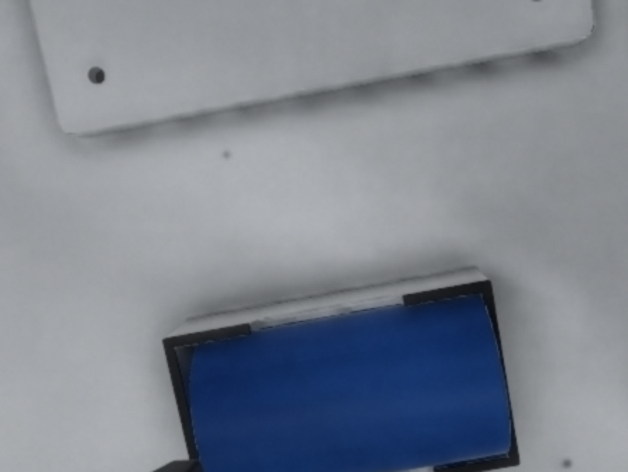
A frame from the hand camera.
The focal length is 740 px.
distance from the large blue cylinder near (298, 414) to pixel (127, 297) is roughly six centimetres
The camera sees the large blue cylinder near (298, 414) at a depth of thirteen centimetres.
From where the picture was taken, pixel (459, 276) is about fifteen centimetres away.
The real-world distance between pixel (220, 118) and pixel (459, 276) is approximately six centimetres.
